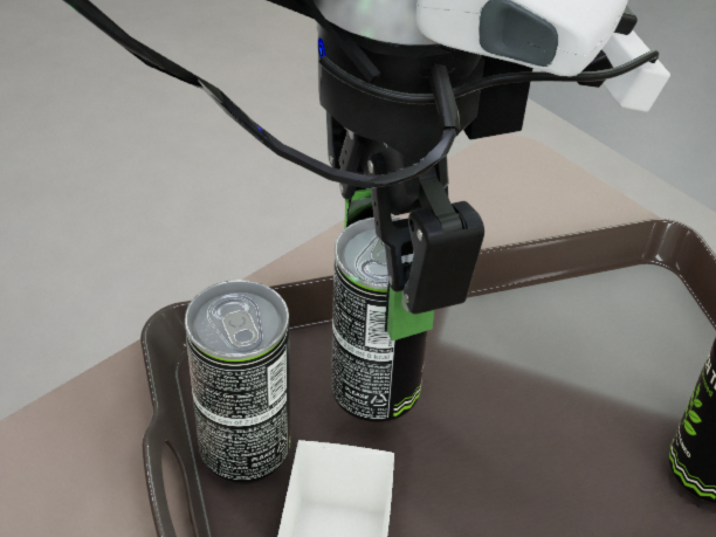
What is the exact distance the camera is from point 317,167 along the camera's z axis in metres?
0.416

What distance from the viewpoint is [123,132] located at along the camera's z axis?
2247 mm

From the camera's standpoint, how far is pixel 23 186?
6.936 ft

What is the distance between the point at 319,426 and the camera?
63.6 cm

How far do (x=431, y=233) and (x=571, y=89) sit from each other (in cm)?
207.9

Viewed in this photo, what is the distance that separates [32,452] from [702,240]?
461 millimetres

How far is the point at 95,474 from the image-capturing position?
2.006ft

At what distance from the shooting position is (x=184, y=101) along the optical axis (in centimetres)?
233.4

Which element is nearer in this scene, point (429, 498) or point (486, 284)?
point (429, 498)

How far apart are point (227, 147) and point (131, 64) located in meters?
0.379

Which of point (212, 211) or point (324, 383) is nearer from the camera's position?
point (324, 383)

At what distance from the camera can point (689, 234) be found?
2.418ft

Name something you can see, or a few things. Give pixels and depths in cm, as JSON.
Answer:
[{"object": "paper donut holder", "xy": [353, 502], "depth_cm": 59.2}]

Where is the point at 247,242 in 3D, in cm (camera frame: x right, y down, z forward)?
(-21.2, -4.9, 202.6)

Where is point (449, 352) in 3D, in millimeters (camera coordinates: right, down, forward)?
(59, 54, 681)

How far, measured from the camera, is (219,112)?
230.9cm

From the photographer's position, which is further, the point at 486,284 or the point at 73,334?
the point at 73,334

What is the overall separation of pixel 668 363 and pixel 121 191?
1600 millimetres
